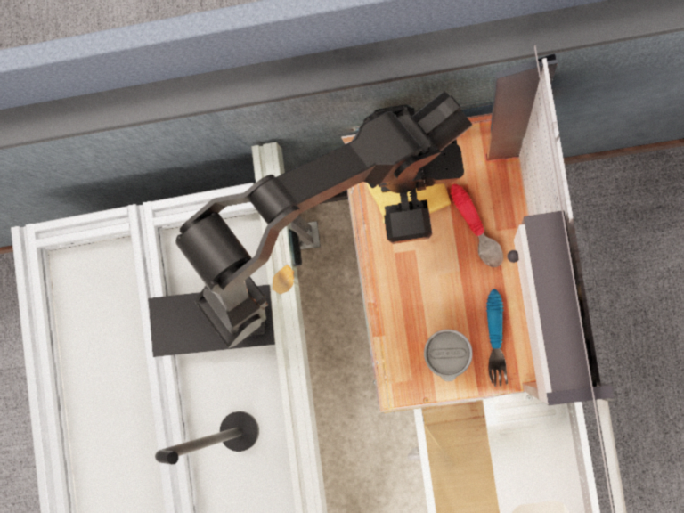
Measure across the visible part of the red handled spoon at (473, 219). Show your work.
Physical span ≈ 13.6 cm
Endpoints: (455, 183), (497, 267)
Span in pixels = √((497 − 455)² + (267 − 183)²) = 94 px
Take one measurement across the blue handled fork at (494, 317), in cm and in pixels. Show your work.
Physical span ≈ 11.5 cm
Endpoints: (493, 289), (497, 369)
Span in pixels = √((497 − 493)² + (369 − 289)²) = 80 px
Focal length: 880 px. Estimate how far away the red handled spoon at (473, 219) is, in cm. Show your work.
Depth = focal length × physical span ÷ span in pixels = 880 × 13.6 ÷ 94 = 127.3 cm
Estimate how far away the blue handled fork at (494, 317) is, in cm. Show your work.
Depth = focal length × physical span ÷ span in pixels = 880 × 11.5 ÷ 80 = 126.5 cm
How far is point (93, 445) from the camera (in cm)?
137.7
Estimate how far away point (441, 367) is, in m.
1.225
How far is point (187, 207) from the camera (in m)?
1.370
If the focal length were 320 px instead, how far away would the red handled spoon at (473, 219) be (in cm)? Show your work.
Depth = focal length × physical span ÷ span in pixels = 320 × 13.6 ÷ 94 = 46.3 cm
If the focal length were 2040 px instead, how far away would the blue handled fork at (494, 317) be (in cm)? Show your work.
Depth = focal length × physical span ÷ span in pixels = 2040 × 11.5 ÷ 80 = 293.2 cm
